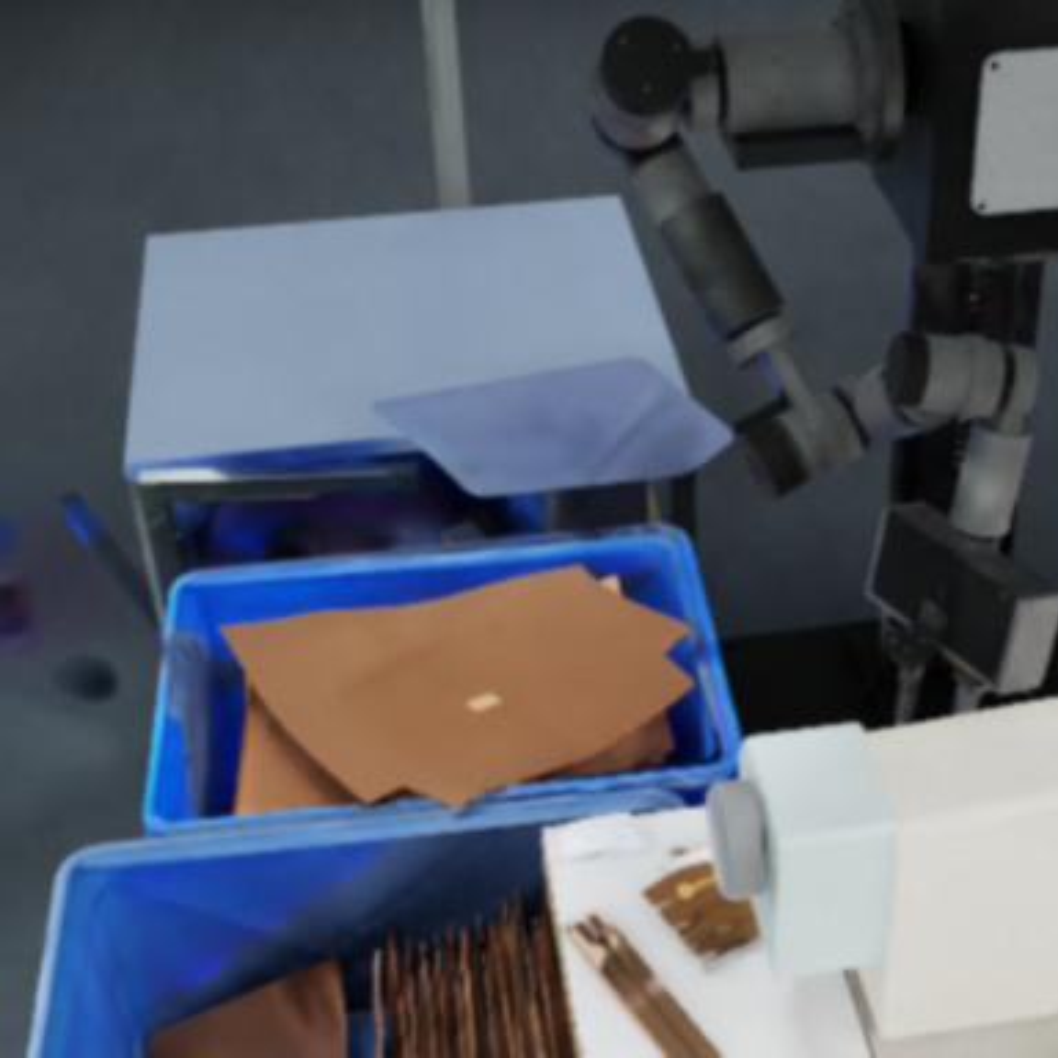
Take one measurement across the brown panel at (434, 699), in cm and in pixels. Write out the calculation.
Actual size ≈ 35.6 cm
Edges: (281, 726), (669, 659)
Size in pixels = √((669 − 281)² + (726 − 659)²) = 394 px
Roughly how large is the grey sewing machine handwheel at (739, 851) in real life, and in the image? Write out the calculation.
Actual size ≈ 7.6 cm
Edges: (729, 779), (746, 897)
Size in pixels = √((746 − 729)² + (897 − 779)²) = 119 px
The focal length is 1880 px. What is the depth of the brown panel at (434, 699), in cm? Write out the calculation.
Depth = focal length × actual size / size in pixels = 1880 × 35.6 / 394 = 169.9 cm
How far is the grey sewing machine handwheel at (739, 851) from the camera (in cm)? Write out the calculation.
Depth = focal length × actual size / size in pixels = 1880 × 7.6 / 119 = 120.1 cm
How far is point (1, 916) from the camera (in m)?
2.422
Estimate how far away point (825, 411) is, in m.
1.569
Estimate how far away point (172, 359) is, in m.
2.556
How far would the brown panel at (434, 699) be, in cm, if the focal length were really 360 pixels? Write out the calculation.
Depth = focal length × actual size / size in pixels = 360 × 35.6 / 394 = 32.5 cm
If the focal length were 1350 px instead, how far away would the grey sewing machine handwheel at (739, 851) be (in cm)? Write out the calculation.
Depth = focal length × actual size / size in pixels = 1350 × 7.6 / 119 = 86.2 cm
